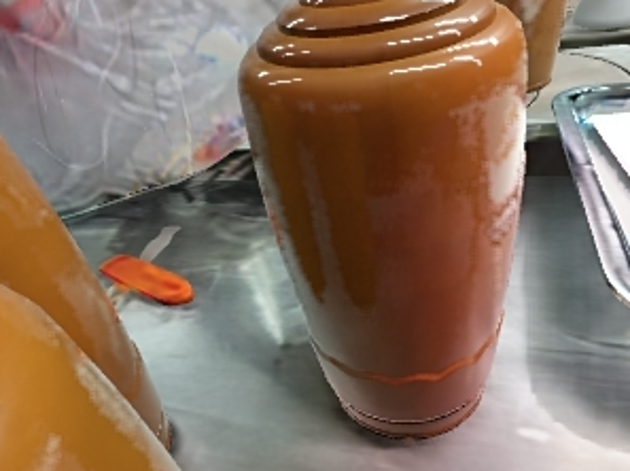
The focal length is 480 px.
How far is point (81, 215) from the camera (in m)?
0.423
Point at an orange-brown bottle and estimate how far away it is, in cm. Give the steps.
Pixel: (395, 242)
Edge pixels: (252, 155), (525, 155)
Size in the image = 525 − 252 = 273 px
Physical size ≈ 7.7 cm
Distance from the camera = focal length × physical size / size in the image = 480 × 7.7 / 273 = 13.5 cm
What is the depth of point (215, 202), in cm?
40.2
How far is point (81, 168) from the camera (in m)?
0.366
